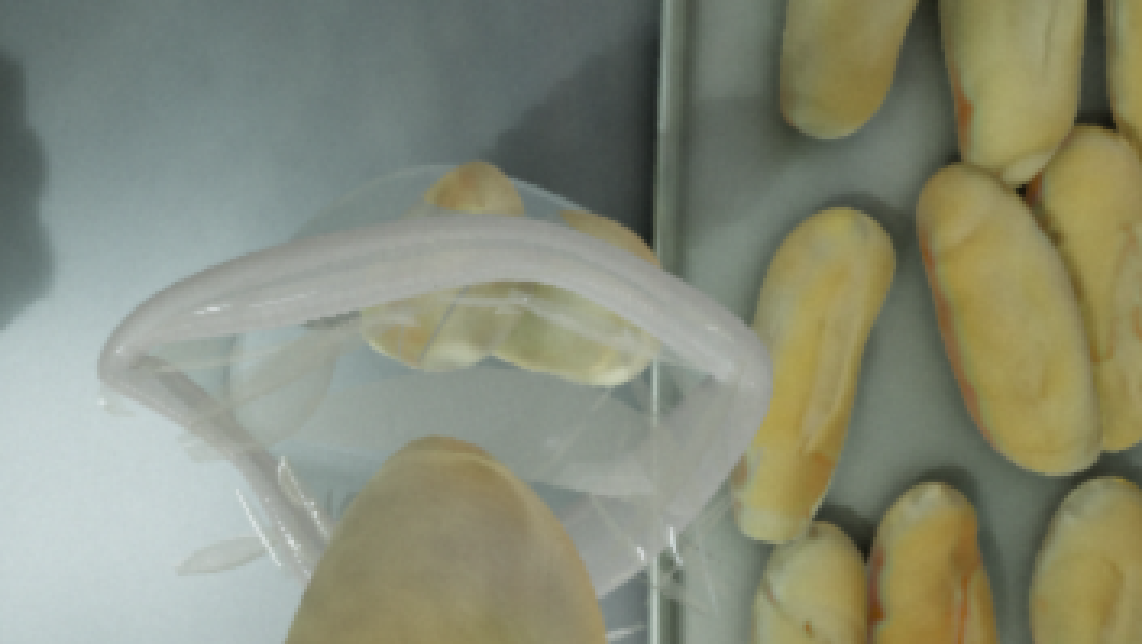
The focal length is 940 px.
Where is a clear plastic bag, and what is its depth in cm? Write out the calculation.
Location: (693, 412)
Edges: (97, 360), (769, 403)
Size in pixels = sqrt((769 - 97)**2 + (403 - 360)**2) = 673 px
Physical size ~ 17.2 cm
Distance from the camera = focal length * physical size / size in pixels = 940 * 17.2 / 673 = 24.0 cm
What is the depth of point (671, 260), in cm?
42.8
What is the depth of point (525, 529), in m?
0.111
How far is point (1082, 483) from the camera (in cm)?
45.8
